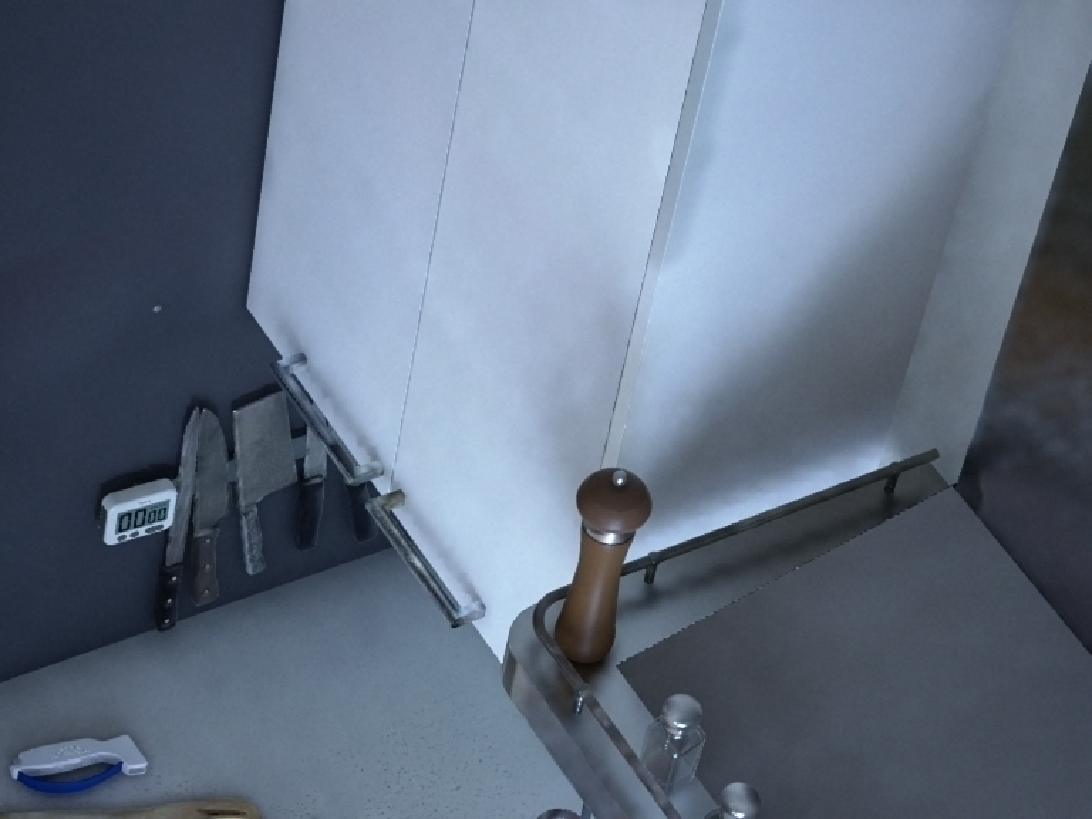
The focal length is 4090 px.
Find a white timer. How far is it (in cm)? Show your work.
Pixel: (122, 525)
Edges: (99, 522), (176, 500)
Span in the image = √((176 - 99)² + (522 - 500)²) = 80 px
Real span ≈ 8.4 cm
Depth = focal length × real span / span in the image = 4090 × 8.4 / 80 = 429.4 cm
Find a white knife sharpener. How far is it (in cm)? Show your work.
Pixel: (90, 747)
Edges: (14, 777), (140, 752)
Span in the image = √((140 - 14)² + (777 - 752)²) = 128 px
Real span ≈ 13.8 cm
Depth = focal length × real span / span in the image = 4090 × 13.8 / 128 = 441.0 cm
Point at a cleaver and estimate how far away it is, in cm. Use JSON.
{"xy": [258, 438], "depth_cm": 437.9}
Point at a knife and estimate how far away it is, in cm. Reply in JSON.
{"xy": [310, 523], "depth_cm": 453.6}
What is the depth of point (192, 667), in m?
4.533
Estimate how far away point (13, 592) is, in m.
4.376
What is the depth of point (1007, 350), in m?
3.208
